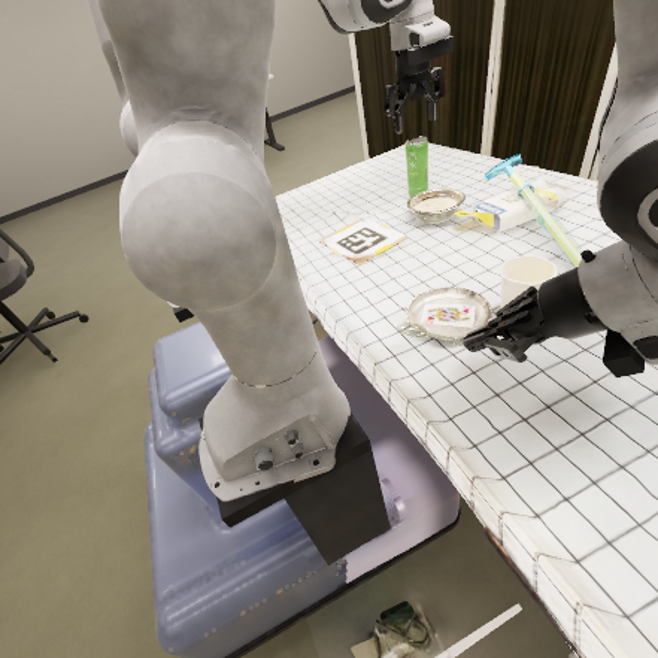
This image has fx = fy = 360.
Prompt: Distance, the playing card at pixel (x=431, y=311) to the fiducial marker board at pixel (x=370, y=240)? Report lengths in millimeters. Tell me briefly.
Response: Roughly 305 millimetres in a straight line.

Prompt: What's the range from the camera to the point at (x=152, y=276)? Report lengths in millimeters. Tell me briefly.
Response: 214 millimetres.

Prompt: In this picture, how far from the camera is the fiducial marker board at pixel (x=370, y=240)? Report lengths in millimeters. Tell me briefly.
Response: Somewhere near 891 millimetres.

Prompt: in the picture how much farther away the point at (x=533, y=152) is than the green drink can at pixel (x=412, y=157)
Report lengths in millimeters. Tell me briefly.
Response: I'd say 337 millimetres.

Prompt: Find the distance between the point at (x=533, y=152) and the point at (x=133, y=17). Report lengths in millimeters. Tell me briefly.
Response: I get 1397 millimetres.

